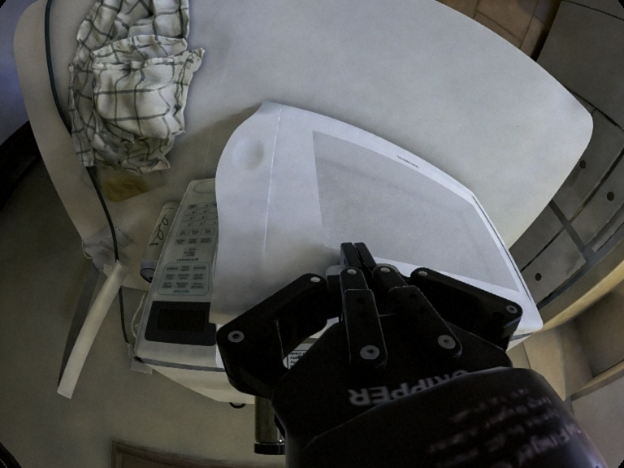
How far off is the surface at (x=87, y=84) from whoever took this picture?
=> 245 mm
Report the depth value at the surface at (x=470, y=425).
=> 29 mm
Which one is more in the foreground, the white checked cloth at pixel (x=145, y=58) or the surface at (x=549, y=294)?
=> the white checked cloth at pixel (x=145, y=58)
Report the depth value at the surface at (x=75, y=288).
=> 661 mm
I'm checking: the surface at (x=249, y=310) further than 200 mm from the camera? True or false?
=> false
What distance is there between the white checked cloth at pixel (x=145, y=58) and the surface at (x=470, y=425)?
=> 424 mm
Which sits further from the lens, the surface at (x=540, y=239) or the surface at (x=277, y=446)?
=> the surface at (x=540, y=239)
